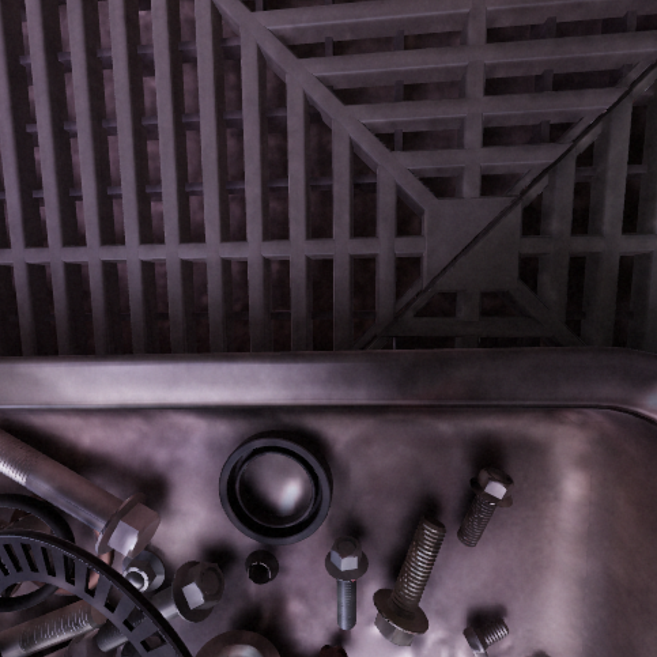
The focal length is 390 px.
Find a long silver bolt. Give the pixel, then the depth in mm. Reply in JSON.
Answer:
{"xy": [123, 531], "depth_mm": 110}

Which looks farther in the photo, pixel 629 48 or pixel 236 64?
pixel 236 64

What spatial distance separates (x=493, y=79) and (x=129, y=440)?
0.160 metres

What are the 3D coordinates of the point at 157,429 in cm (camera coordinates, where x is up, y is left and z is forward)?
(-3.2, 5.4, 12.3)

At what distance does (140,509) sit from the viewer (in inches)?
4.54

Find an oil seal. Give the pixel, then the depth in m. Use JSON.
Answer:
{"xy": [238, 498], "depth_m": 0.116}

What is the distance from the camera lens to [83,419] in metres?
0.124

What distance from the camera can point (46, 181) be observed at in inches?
4.86

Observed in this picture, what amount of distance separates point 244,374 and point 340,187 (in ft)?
0.203

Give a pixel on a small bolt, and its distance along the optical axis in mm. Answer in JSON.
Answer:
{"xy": [343, 550], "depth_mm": 110}

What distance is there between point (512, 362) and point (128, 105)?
127 mm

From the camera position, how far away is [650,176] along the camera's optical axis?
0.107 metres

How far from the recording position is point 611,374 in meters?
0.076

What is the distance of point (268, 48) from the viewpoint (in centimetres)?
11.3

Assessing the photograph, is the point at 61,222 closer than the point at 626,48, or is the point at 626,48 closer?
the point at 626,48

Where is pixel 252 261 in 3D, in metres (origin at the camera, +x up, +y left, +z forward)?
(0.019, 0.023, 0.118)

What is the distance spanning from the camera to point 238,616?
0.413 ft

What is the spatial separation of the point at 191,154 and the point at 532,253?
113 mm

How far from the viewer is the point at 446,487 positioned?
0.375 feet

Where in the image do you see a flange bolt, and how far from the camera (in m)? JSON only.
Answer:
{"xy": [400, 600], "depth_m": 0.107}

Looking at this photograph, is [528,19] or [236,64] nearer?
[528,19]
